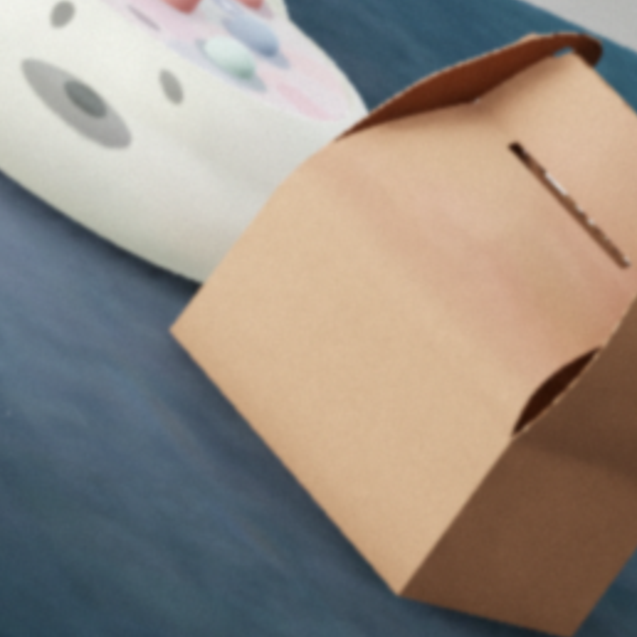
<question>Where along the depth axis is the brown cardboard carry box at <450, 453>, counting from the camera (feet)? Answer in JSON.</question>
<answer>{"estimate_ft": 4.8}</answer>
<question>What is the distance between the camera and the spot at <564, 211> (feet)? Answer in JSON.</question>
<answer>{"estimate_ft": 4.9}</answer>
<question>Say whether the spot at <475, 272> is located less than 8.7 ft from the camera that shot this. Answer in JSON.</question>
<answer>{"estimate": true}</answer>
